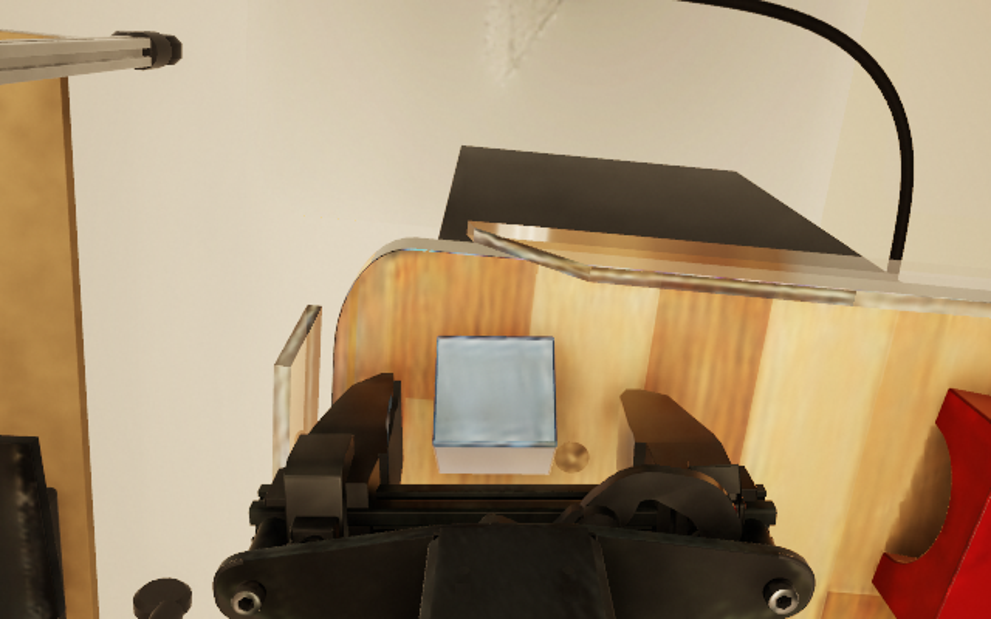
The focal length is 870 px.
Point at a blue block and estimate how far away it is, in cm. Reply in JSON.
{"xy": [517, 401], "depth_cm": 20.9}
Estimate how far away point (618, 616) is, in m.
0.15
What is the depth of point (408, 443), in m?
0.23
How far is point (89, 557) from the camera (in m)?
0.66
